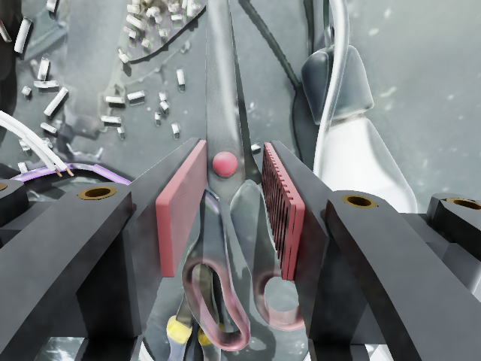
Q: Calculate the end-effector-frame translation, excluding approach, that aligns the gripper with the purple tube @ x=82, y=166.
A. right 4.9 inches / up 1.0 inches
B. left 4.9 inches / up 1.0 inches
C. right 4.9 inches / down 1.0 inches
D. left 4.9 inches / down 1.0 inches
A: D. left 4.9 inches / down 1.0 inches
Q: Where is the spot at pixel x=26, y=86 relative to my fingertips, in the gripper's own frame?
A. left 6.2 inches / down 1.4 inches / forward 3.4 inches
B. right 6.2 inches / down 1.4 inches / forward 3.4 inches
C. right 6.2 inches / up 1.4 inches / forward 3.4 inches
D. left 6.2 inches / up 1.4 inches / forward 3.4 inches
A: D. left 6.2 inches / up 1.4 inches / forward 3.4 inches
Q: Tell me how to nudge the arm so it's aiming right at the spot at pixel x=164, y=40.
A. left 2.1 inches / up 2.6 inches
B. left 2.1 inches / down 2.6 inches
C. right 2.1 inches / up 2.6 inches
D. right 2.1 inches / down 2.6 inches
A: A. left 2.1 inches / up 2.6 inches
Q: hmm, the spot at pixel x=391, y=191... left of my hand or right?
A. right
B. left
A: A. right
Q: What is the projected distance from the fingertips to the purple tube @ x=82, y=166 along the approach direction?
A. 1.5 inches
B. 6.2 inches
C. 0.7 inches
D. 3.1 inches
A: D. 3.1 inches
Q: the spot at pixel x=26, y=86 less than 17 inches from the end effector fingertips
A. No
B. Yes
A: B. Yes
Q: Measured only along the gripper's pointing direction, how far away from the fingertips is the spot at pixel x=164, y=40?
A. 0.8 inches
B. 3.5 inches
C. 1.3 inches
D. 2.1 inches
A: B. 3.5 inches
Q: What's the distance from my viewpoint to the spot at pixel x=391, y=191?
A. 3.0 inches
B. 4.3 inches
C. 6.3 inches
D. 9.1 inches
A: C. 6.3 inches
